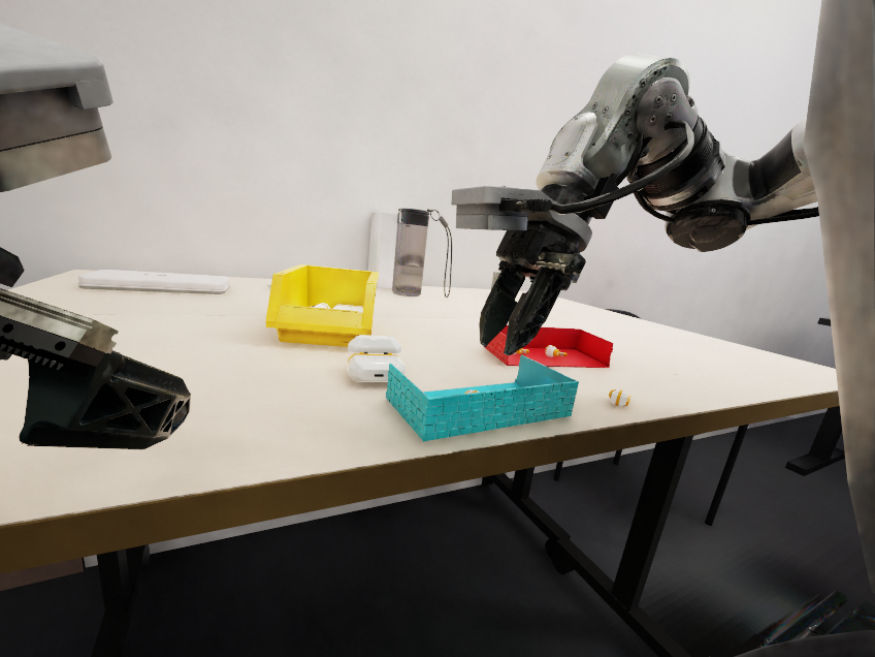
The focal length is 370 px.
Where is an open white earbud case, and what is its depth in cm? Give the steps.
Pixel: (373, 369)
Edges: (348, 358), (400, 358)
Span in the image = 400 - 348 = 52 px
Real span ≈ 5.0 cm
Distance from the camera = focal length * real span / span in the image = 370 * 5.0 / 52 = 35.6 cm
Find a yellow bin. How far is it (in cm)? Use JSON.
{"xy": [321, 284], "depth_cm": 57.4}
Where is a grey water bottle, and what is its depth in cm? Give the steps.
Pixel: (410, 270)
Edges: (405, 296), (412, 225)
Span in the image = sqrt((412 - 405)^2 + (296 - 225)^2) = 71 px
Real span ≈ 15.8 cm
Distance from the camera = focal length * real span / span in the image = 370 * 15.8 / 71 = 82.3 cm
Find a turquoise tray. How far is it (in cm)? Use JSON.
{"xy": [431, 415], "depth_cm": 26.0}
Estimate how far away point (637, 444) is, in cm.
34.2
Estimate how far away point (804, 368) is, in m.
0.601
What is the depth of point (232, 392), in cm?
30.8
